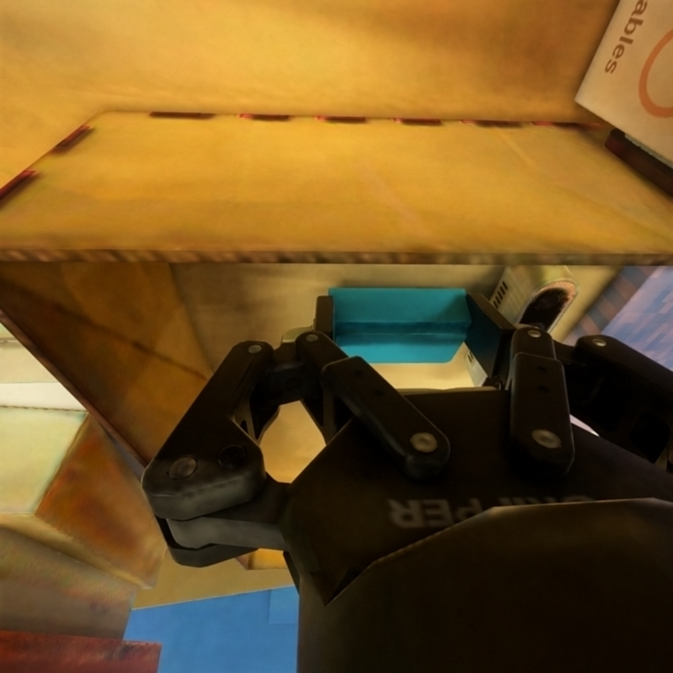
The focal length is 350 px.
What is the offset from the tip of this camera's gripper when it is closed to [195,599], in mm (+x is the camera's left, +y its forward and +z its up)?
(245, 373, -417)

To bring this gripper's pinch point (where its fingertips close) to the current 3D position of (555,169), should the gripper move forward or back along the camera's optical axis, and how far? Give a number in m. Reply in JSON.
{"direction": "back", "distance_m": 0.073}

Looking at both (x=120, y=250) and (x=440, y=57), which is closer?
(x=120, y=250)

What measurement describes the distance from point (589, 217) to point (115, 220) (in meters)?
0.102

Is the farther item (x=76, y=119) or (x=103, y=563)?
(x=103, y=563)

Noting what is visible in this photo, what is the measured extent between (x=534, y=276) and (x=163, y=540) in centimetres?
31.1

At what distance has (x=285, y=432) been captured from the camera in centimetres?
28.5

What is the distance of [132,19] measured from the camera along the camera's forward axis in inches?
3.94

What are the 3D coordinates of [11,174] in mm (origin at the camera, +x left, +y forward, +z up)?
(121, 131, 60)

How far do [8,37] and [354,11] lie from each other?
3.96 inches

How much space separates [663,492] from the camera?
69 mm

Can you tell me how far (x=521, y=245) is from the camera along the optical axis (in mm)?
71

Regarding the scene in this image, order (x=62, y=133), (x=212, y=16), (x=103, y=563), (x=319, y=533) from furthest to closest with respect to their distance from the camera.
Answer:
(x=103, y=563) > (x=62, y=133) > (x=212, y=16) > (x=319, y=533)

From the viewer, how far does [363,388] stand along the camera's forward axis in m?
0.088

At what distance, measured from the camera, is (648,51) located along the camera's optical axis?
0.298ft

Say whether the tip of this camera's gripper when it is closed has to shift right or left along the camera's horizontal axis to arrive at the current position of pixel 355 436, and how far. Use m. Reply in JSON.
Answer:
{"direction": "left", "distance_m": 0.024}

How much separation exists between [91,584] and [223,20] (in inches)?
10.54

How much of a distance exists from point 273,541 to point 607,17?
0.548ft

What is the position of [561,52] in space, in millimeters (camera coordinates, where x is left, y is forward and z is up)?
(-70, 109, 88)

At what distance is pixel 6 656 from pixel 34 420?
7.9cm

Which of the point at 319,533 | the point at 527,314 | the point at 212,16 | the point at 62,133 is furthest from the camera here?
the point at 527,314

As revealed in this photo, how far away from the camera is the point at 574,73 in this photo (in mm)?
113

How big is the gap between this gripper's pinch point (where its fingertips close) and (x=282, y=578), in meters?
0.584

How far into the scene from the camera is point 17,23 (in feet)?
0.328

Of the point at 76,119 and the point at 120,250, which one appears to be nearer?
the point at 120,250

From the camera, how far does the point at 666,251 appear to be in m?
0.071

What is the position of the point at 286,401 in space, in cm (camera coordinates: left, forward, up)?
(1.7, 12.0, -2.2)
